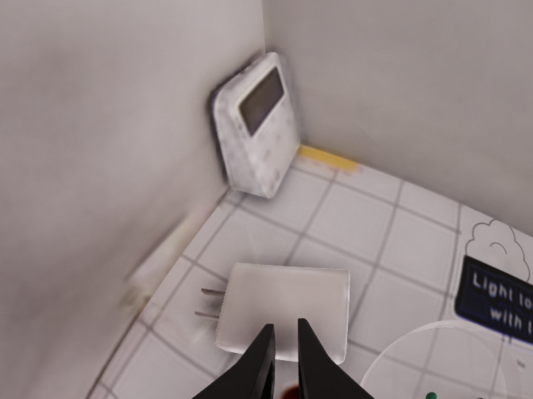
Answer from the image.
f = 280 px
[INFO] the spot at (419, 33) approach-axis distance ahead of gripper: 5.7 centimeters
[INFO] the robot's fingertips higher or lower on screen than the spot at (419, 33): Lower
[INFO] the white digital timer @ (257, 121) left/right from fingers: 1.8 centimeters left
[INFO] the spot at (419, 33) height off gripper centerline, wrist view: 13.0 centimeters up
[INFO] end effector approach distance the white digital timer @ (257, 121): 8.3 centimeters
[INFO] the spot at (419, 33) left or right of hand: Right
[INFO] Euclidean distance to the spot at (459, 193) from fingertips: 15.7 centimeters
